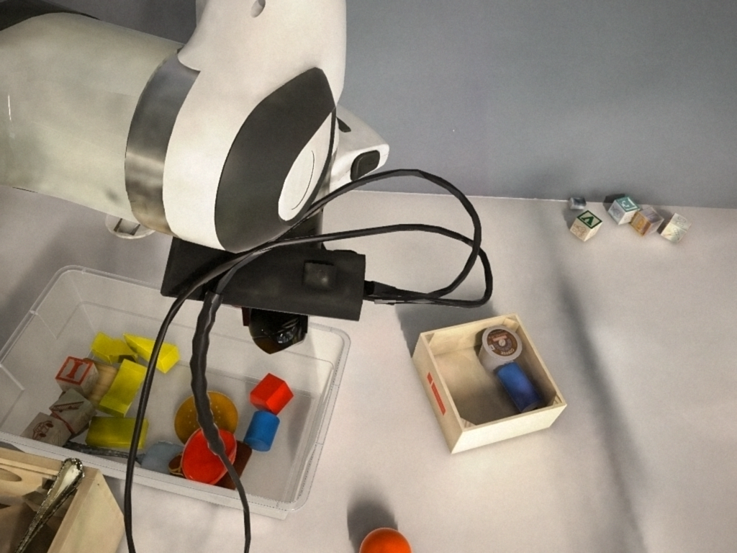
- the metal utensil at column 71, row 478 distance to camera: 0.496 m
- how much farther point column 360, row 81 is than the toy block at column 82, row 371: 0.128 m
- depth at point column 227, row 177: 0.269 m
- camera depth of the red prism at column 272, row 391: 0.678 m
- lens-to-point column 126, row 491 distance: 0.389 m
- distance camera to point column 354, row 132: 0.449 m
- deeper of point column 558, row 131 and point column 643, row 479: point column 558, row 131
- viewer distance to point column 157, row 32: 0.729 m
